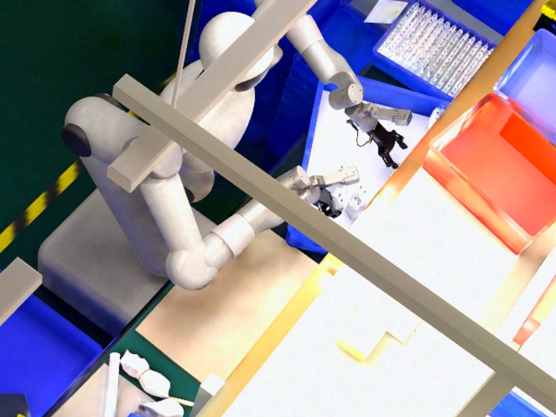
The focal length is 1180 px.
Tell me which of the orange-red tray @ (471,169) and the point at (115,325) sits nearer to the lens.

orange-red tray @ (471,169)

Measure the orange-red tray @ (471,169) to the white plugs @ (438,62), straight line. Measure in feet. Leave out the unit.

2.5

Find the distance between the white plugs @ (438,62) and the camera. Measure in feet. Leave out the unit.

12.2

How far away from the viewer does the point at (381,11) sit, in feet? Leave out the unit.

12.5

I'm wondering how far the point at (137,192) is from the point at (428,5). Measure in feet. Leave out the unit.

3.7

